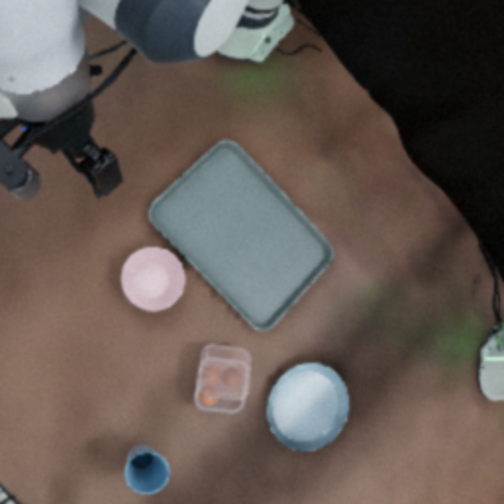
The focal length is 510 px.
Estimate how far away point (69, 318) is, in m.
0.951
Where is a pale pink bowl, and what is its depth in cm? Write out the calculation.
Position in the image: (150, 273)
Endpoints: (152, 247), (152, 311)
Span in the image = 311 - 247 = 64 px
Real span ≈ 12.1 cm
Distance from the camera = focal length * real span / span in the image = 510 * 12.1 / 64 = 96.4 cm
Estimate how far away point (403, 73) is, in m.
0.982
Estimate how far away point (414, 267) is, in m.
1.117
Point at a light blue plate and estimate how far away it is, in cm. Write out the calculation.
Position in the image: (306, 426)
Endpoints: (276, 438), (339, 375)
Span in the image = sqrt((339 - 276)^2 + (438 - 375)^2) = 89 px
Real span ≈ 18.7 cm
Distance from the camera = focal length * real span / span in the image = 510 * 18.7 / 89 = 107.2 cm
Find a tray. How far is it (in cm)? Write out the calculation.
Position in the image: (228, 240)
Endpoints: (184, 173), (301, 294)
Span in the image = sqrt((301 - 184)^2 + (294 - 173)^2) = 168 px
Real span ≈ 34.5 cm
Distance from the camera = focal length * real span / span in the image = 510 * 34.5 / 168 = 104.7 cm
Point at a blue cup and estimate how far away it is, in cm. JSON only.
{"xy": [150, 481], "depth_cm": 90.0}
